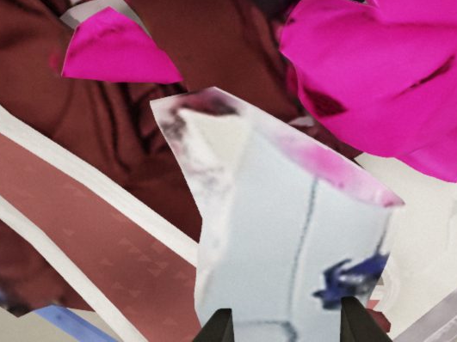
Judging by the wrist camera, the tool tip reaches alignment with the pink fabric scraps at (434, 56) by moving up.
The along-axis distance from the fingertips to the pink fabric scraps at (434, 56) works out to 7 cm.
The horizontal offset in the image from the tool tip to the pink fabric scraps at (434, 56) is 5 cm to the right.
